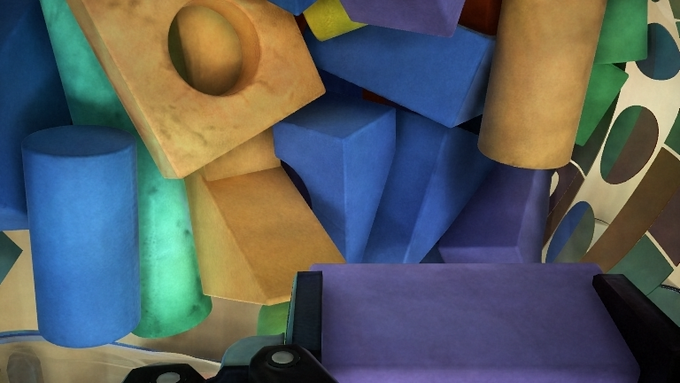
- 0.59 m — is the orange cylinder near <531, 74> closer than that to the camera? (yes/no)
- yes
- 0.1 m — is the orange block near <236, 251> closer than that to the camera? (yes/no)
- no
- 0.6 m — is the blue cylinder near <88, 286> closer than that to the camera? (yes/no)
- yes
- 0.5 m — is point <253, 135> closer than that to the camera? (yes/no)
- yes
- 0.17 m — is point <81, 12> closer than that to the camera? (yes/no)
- no
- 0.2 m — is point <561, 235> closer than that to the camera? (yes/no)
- no
